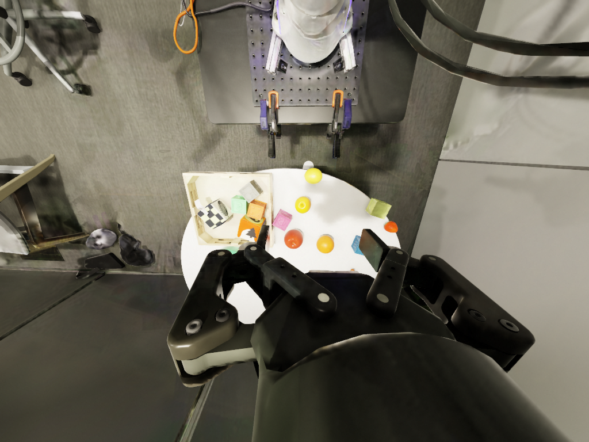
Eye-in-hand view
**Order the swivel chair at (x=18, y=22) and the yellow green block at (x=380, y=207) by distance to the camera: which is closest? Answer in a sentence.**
Checking the swivel chair at (x=18, y=22) against the yellow green block at (x=380, y=207), the one with less depth is the yellow green block.

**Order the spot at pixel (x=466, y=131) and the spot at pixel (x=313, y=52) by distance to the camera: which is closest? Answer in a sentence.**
Checking the spot at pixel (x=466, y=131) against the spot at pixel (x=313, y=52), the one with less depth is the spot at pixel (x=313, y=52).

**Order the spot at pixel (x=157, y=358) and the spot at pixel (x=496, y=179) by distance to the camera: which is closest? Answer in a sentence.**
Checking the spot at pixel (x=157, y=358) against the spot at pixel (x=496, y=179), the one with less depth is the spot at pixel (x=496, y=179).

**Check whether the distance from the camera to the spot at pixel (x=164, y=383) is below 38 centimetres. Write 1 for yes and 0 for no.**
0

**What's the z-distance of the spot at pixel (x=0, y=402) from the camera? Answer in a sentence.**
The distance from the camera to the spot at pixel (x=0, y=402) comes out to 87.0 centimetres.

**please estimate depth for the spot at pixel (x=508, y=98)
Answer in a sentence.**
The range from the camera to the spot at pixel (x=508, y=98) is 82.1 centimetres.

